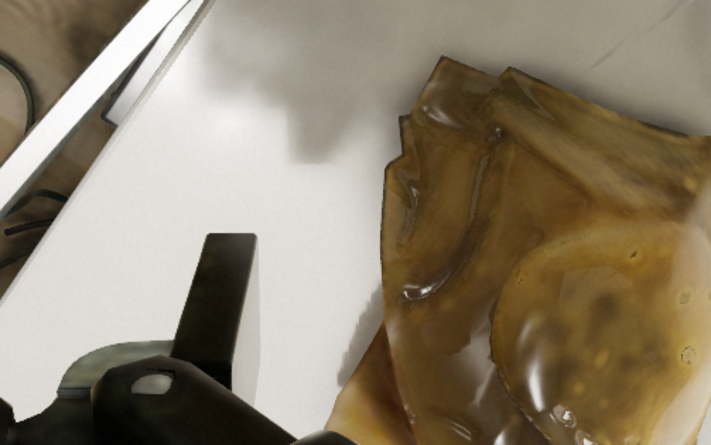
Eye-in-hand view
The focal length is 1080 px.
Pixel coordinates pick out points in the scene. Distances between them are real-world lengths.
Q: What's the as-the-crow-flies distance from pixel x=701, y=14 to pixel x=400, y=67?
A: Pixel x=701, y=14 and pixel x=400, y=67 sit about 5.4 cm from each other.
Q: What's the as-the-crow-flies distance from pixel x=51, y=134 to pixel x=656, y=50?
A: Pixel x=51, y=134 and pixel x=656, y=50 sit about 17.5 cm from each other.
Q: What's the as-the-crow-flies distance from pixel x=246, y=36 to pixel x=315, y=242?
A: Pixel x=246, y=36 and pixel x=315, y=242 sit about 4.2 cm from each other.
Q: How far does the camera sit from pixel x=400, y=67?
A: Along the camera's viewing axis, pixel x=400, y=67 is 19.2 cm out.
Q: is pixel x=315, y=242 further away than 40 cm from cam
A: no
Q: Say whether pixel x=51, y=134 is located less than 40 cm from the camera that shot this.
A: yes
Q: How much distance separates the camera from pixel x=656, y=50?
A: From where the picture was taken, pixel x=656, y=50 is about 19.0 cm away.
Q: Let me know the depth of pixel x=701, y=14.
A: Seen from the camera, pixel x=701, y=14 lies at a depth of 18.7 cm.
